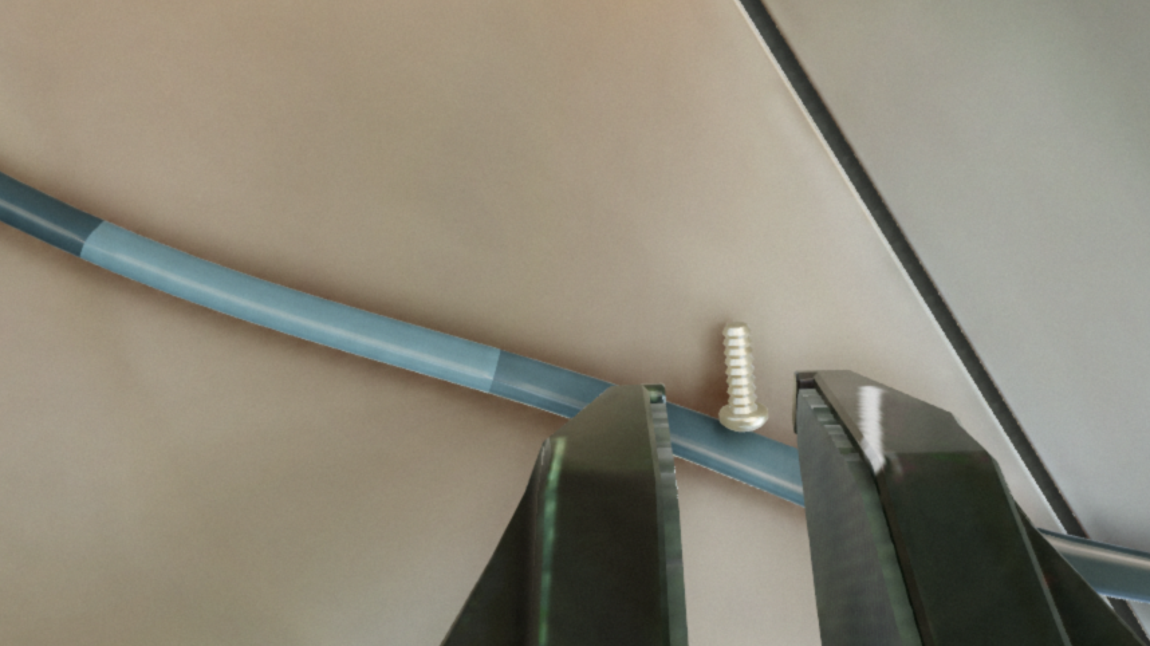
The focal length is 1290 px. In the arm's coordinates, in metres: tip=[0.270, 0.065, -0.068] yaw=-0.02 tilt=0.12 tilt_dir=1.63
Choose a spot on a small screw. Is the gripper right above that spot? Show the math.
Small screw: pixel (740, 339)
Where the gripper would land: (728, 366)
Gap right in the image: about 0.001 m
Gap up in the image: about 0.003 m
Image right, in the arm's axes = (cos(yaw), sin(yaw)) = (cos(-0.02), sin(-0.02)) = (1.000, -0.020)
Image up, in the arm's axes = (-sin(yaw), cos(yaw)) = (0.020, 1.000)
Move = gap right * image right + gap up * image up = 0.001 * (1.000, -0.020) + 0.003 * (0.020, 1.000) = (0.001, 0.003) m
Goal = tip + move = (0.270, 0.065) + (0.001, 0.003) = (0.271, 0.068) m
Distance to move = sqrt(0.001^2 + 0.003^2) = 0.003 m
Lined up (within 0.02 m)? 0.003 < 0.02, so yes
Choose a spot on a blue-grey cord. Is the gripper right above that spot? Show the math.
Blue-grey cord: pixel (205, 290)
Where the gripper would land: (728, 366)
Gap right in the image: about -0.045 m
Gap up in the image: about 0.009 m
Image right, in the arm's axes = (cos(yaw), sin(yaw)) = (cos(-0.02), sin(-0.02)) = (1.000, -0.020)
Image up, in the arm's axes = (-sin(yaw), cos(yaw)) = (0.020, 1.000)
Move = gap right * image right + gap up * image up = -0.045 * (1.000, -0.020) + 0.009 * (0.020, 1.000) = (-0.045, 0.010) m
Goal = tip + move = (0.270, 0.065) + (-0.045, 0.010) = (0.225, 0.075) m
Distance to move = sqrt((-0.045)^2 + 0.010^2) = 0.046 m
Lined up (within 0.02 m)? 0.046 >= 0.02, so no
